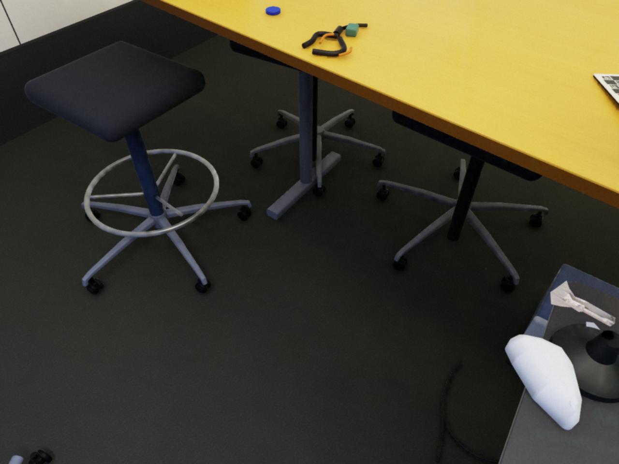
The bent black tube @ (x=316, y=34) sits 1.08 meters from the camera.
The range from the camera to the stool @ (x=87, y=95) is 1.45 meters.
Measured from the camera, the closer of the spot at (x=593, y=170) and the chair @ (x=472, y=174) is the spot at (x=593, y=170).
